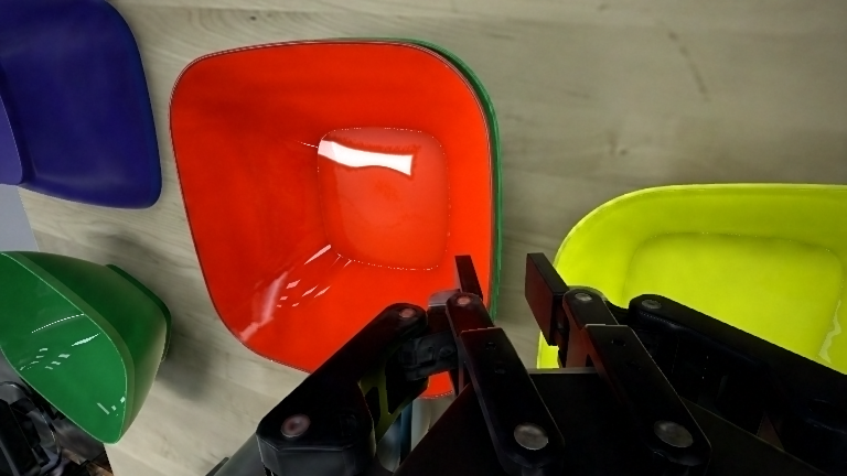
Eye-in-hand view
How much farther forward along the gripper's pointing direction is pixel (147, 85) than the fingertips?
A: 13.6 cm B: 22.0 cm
B
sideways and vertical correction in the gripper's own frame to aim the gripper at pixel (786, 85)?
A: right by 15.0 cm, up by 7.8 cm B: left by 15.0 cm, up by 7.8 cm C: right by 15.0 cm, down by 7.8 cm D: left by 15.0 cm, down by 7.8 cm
A
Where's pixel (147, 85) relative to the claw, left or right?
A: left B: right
A
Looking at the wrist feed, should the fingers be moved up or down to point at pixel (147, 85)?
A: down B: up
B
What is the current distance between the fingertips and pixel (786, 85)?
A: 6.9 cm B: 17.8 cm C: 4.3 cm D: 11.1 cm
B
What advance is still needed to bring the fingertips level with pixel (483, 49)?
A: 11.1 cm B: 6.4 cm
A
